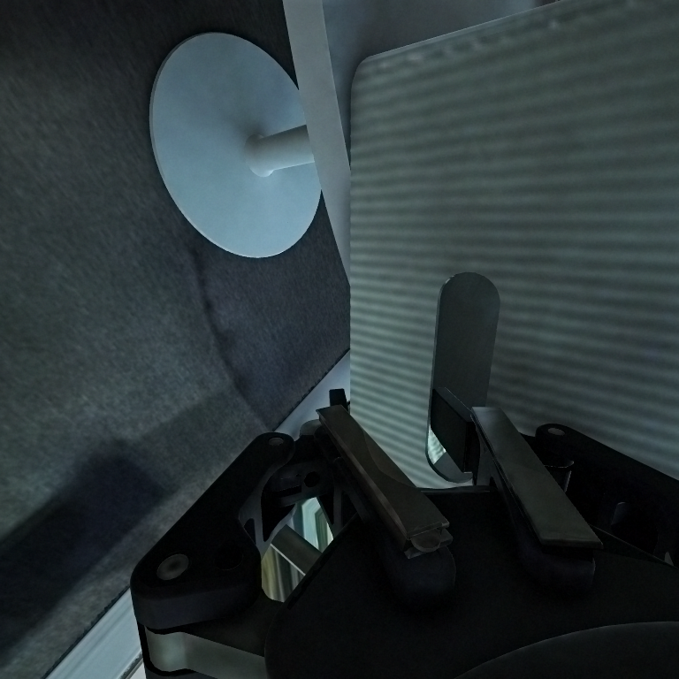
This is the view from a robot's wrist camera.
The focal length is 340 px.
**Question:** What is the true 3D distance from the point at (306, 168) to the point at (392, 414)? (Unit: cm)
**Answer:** around 103.9 centimetres

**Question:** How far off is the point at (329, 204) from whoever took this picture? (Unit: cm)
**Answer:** around 17.7 centimetres

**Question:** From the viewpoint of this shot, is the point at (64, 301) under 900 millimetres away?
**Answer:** yep

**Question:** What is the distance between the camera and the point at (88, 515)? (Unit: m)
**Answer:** around 0.779 metres

